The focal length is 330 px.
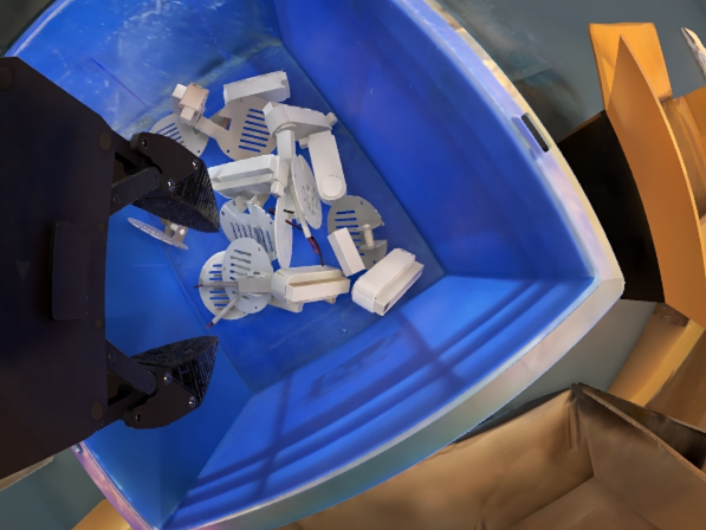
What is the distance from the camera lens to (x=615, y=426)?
25.3 centimetres

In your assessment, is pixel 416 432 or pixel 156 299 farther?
pixel 156 299

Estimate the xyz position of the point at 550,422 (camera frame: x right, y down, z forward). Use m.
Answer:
(0.252, 0.203, 0.332)

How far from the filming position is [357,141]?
1.097ft

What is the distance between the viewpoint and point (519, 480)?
33.0 cm

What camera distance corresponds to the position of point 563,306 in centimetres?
12.6

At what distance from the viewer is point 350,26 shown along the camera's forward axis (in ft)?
0.603

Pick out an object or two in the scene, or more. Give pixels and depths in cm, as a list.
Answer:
- white fixture [286, 204]: 29.7 cm
- white plastic component [330, 180]: 30.2 cm

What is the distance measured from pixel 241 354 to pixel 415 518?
1.000 feet

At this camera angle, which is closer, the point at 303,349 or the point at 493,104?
the point at 493,104

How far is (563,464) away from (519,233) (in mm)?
392

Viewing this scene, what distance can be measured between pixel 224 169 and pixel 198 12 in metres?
0.172

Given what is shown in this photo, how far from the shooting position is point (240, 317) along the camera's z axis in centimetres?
33.0

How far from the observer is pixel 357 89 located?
247 mm

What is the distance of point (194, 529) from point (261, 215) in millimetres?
247

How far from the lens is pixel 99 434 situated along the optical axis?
0.426 ft

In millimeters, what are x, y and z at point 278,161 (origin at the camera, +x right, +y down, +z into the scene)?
(-63, -88, 263)

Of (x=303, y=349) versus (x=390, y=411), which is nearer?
(x=390, y=411)
